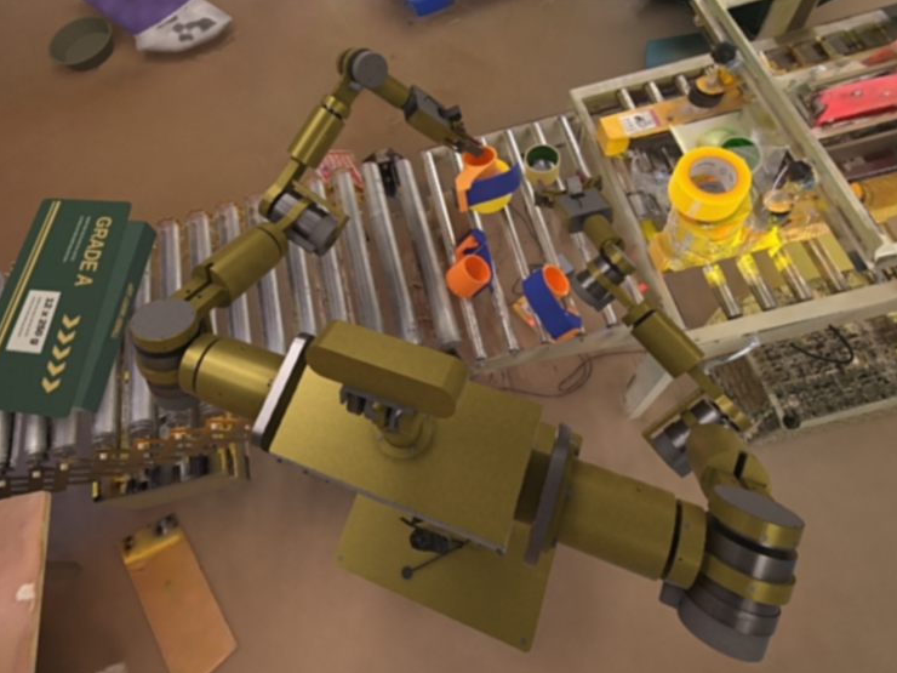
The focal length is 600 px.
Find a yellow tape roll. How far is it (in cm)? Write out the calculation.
Pixel: (704, 201)
Endpoints: (692, 218), (726, 150)
Size in pixels = √((726 − 692)² + (218 − 150)²) = 76 px
Actual size ≈ 13.1 cm
Depth = focal length × actual size / size in pixels = 600 × 13.1 / 76 = 103.4 cm
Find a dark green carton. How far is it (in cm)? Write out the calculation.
Pixel: (23, 353)
Endpoints: (23, 413), (94, 200)
Size in pixels = √((94 − 23)² + (413 − 200)²) = 225 px
Actual size ≈ 50.7 cm
Depth = focal length × actual size / size in pixels = 600 × 50.7 / 225 = 135.2 cm
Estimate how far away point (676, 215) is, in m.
1.106
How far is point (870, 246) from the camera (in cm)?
99.9
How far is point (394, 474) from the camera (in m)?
0.696
